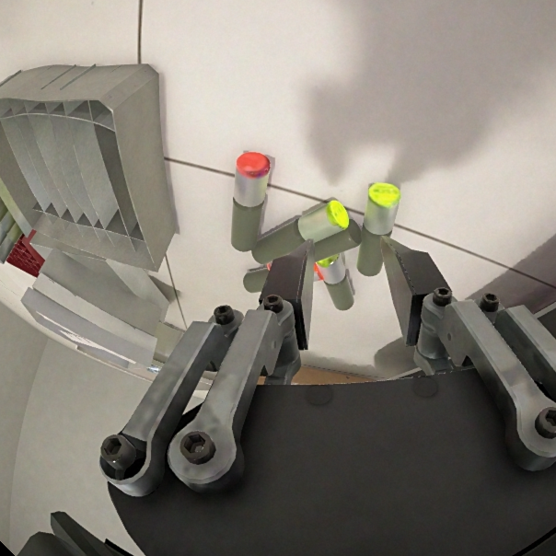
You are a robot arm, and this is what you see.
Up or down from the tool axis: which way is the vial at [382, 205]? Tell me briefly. Move the gripper up.
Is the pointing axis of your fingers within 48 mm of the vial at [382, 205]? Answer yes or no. yes
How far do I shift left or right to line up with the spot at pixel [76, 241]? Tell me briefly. Should be 228 mm to the left.
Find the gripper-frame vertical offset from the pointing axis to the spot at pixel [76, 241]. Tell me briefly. Shift 22 mm down.
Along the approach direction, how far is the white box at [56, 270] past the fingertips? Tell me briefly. 53 mm.
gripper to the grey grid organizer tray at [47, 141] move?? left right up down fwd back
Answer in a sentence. 194 mm to the left, 67 mm up and 11 mm forward to get there.
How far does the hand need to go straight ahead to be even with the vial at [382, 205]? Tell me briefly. About 29 mm.
